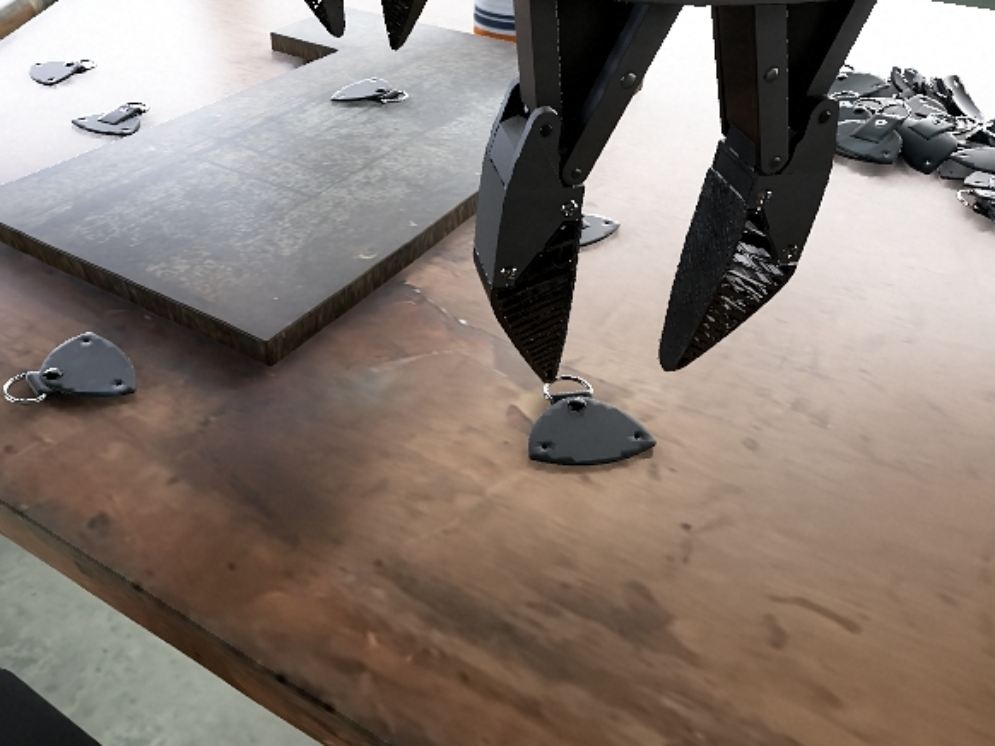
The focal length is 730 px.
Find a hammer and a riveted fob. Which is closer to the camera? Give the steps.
Hammer: pixel (11, 19), depth ≈ 63.0 cm
Riveted fob: pixel (568, 425), depth ≈ 29.9 cm
Compare the depths: 29.9 < 63.0
Closer: riveted fob
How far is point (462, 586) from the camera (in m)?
0.248
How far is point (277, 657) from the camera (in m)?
0.228
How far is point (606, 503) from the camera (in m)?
0.275
